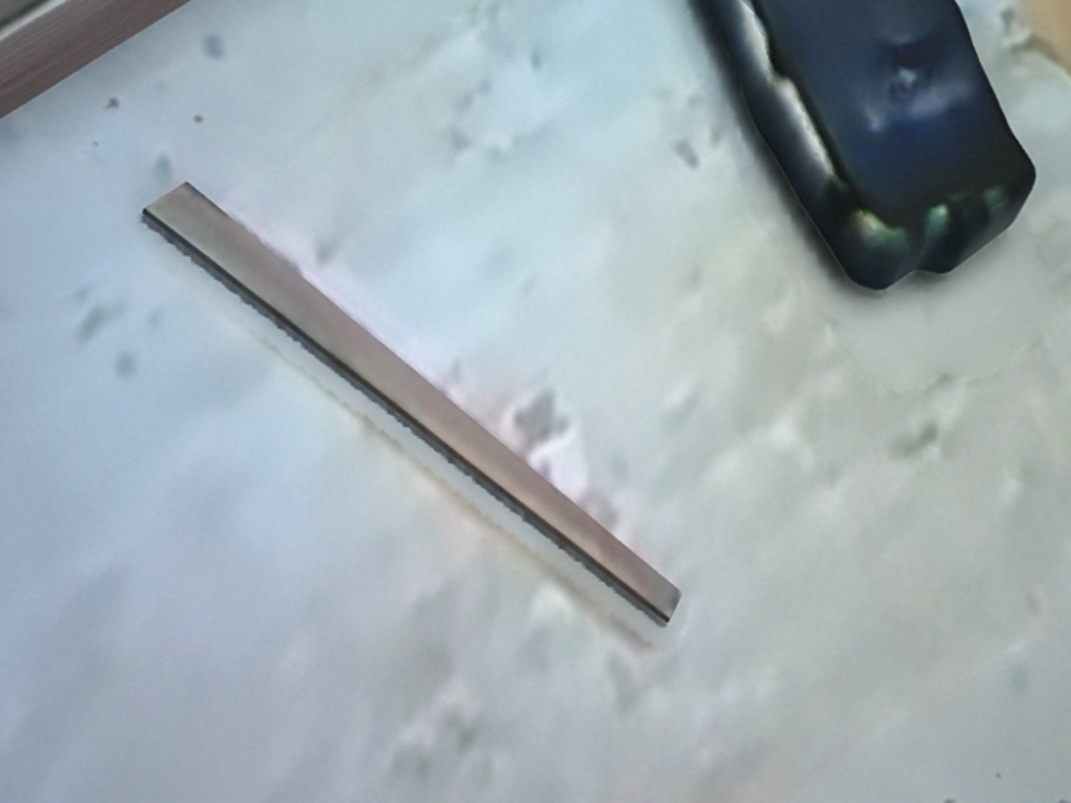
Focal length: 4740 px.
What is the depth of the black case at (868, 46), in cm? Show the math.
True size ~ 6.0 cm
Edge pixels: (746, 104), (959, 4)
Size in the image = sqrt((959 - 746)**2 + (104 - 4)**2) = 235 px
Depth = focal length * true size / size in the image = 4740 * 6.0 / 235 = 121.0 cm
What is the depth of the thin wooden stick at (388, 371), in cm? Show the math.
True size ~ 15.7 cm
Edge pixels: (163, 195), (679, 599)
Size in the image = sqrt((679 - 163)**2 + (599 - 195)**2) = 655 px
Depth = focal length * true size / size in the image = 4740 * 15.7 / 655 = 113.6 cm
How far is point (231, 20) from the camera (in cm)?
116.9
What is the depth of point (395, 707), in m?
1.097
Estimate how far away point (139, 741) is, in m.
1.077
